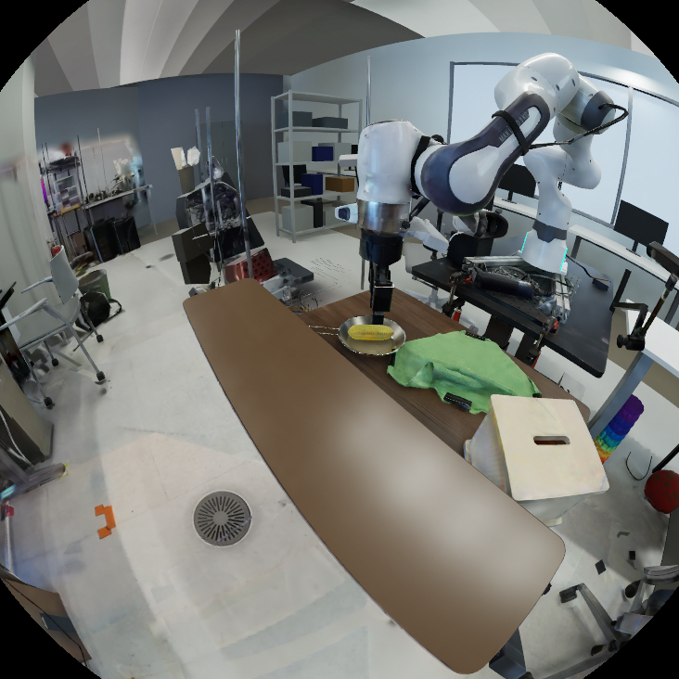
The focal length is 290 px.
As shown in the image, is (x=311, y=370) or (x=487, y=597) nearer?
(x=487, y=597)

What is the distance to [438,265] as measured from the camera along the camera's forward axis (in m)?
0.840

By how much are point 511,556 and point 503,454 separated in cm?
12.0

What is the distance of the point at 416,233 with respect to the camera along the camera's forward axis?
1.402ft

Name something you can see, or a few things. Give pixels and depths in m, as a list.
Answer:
- yellow corn toy (365, 331): 0.577 m
- dark elongated cylinder (496, 279): 0.663 m
- green cloth (461, 372): 0.480 m

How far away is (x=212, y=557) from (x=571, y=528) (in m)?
1.402

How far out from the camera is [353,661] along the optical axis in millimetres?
478

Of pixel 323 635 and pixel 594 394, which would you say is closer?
pixel 323 635

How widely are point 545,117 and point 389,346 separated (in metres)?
0.508

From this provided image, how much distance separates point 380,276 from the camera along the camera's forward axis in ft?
1.511

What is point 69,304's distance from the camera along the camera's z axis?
1300mm

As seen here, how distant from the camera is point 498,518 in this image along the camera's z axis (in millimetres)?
190

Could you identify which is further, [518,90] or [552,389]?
[552,389]

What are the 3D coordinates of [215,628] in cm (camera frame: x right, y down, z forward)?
(-39.8, 92.6, 53.1)

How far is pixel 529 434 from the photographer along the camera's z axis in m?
0.277

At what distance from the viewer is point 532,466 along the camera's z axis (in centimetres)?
24.3

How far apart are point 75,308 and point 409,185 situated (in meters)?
1.936

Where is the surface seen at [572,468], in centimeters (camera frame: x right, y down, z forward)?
(26.4, 14.9, 23.0)
